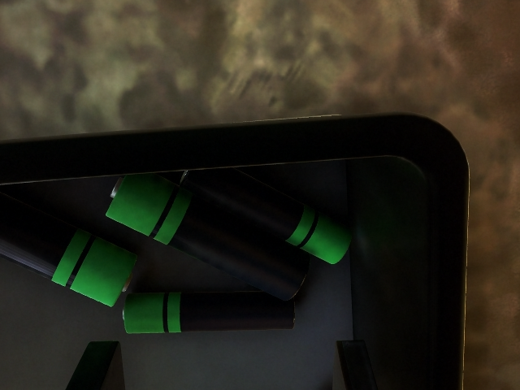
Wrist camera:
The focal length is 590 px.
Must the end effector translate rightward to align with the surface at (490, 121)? Yep.
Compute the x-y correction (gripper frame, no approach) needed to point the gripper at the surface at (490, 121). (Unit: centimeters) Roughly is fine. Right 7 cm / up 5 cm.
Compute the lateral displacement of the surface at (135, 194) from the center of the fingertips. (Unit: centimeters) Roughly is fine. Left 2 cm.
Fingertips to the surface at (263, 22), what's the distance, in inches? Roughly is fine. ~3 in.
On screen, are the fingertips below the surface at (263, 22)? Yep.
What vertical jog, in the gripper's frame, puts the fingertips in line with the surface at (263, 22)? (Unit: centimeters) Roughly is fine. Up 8 cm.
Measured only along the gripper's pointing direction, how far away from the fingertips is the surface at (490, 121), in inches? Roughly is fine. ~1 in.
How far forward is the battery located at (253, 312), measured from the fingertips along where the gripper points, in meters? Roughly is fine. ~0.01 m.
